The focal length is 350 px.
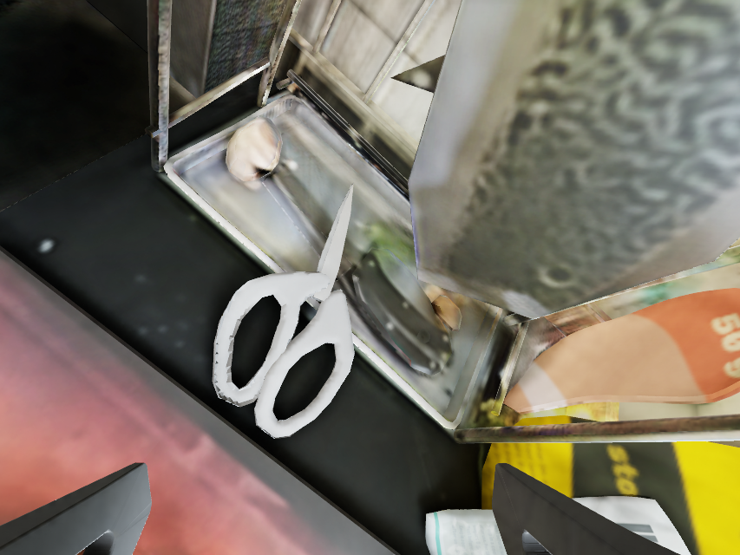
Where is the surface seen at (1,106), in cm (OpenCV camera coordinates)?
(-24.0, -11.1, 20.5)

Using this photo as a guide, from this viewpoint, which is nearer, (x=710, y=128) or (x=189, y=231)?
(x=710, y=128)

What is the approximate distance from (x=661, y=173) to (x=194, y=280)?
241mm

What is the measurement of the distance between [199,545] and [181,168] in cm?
23.4

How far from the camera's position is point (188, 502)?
16.7 centimetres

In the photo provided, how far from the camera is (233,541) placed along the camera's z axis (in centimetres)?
17.0

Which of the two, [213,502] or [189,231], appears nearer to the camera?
[213,502]

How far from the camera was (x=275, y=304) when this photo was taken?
0.25 meters

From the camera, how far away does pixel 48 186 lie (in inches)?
7.95

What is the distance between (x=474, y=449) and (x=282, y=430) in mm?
163

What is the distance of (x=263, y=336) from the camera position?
0.24 m

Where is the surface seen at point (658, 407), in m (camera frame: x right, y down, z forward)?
(0.238, 0.108, 0.314)

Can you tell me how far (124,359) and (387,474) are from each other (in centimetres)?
18.3

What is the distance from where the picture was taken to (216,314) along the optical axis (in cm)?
22.5

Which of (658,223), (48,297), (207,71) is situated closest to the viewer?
(658,223)

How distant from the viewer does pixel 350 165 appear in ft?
1.12

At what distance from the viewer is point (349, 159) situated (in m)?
0.34
